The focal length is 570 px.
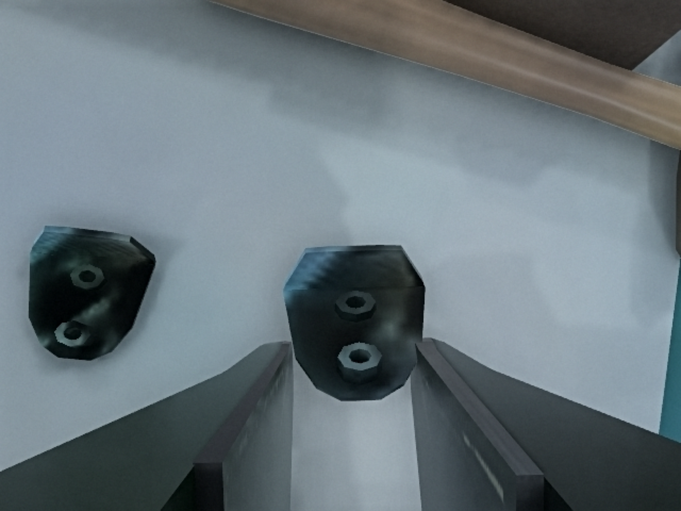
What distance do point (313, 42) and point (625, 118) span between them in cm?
9.2

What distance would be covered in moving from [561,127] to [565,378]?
0.074 metres

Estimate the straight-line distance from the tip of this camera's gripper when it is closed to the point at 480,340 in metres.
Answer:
0.049

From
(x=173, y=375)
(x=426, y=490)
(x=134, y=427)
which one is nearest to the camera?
(x=134, y=427)

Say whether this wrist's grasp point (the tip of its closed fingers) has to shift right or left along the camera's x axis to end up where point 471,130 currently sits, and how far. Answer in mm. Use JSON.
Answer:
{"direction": "right", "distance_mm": 35}

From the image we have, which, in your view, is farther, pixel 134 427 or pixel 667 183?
pixel 667 183

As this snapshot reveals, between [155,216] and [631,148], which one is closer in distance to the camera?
[155,216]

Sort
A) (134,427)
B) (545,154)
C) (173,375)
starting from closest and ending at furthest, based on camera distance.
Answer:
(134,427) → (173,375) → (545,154)

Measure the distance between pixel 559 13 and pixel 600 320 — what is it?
0.283 feet

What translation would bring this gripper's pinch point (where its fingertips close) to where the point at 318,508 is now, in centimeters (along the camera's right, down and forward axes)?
(-0.9, 3.1, 2.0)

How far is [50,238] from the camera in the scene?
140 millimetres

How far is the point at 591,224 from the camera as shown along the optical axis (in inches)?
6.55

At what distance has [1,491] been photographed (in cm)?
5.2

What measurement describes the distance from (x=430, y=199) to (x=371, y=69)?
0.043m

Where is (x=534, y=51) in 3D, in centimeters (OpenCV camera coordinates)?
(5.4, -5.6, 15.8)

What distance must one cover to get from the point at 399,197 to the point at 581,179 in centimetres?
5.6

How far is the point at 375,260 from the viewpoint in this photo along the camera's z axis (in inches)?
4.71

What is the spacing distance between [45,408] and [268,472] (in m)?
0.081

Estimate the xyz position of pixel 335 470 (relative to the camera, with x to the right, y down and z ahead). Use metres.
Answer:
(-0.001, 0.053, 0.143)

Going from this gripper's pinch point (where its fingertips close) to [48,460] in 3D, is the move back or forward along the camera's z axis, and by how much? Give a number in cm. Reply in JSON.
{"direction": "back", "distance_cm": 6.2}

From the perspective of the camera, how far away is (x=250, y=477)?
0.071 meters

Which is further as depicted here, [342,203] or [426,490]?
[342,203]

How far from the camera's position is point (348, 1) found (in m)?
0.153

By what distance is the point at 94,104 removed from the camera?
0.155 meters

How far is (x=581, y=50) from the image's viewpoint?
6.69 inches

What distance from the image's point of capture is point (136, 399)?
0.140 m

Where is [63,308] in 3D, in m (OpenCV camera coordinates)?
(-0.068, 0.013, 0.141)
